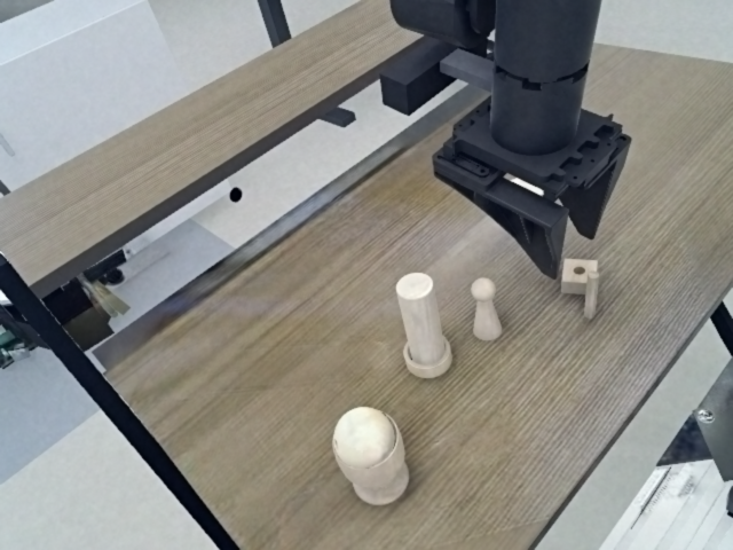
<question>distance camera the wooden ring at pixel <446, 361>
Report lengths in cm. Round it. Say it as you would aloud.</question>
<answer>forty-eight centimetres</answer>
<question>Farther one, the thin wooden pole at pixel <591, 308> or the wooden egg cup at pixel <394, 474>?</question>
<answer>the thin wooden pole</answer>
<question>Give me the depth of the thick wooden cylinder at pixel <419, 315>. Report lengths in cm. Round it. Say it as you would aloud.</question>
<answer>forty-four centimetres</answer>
<question>Guess how far the spot at <121, 354> is from the lens. Report lengths in cm. Round it. Say it as you would aloud.</question>
<answer>fifty-nine centimetres</answer>
<question>Looking at this photo, is the spot at <10, 285> farther from the camera than the spot at <22, 38>? (yes/no)</question>
<answer>no</answer>
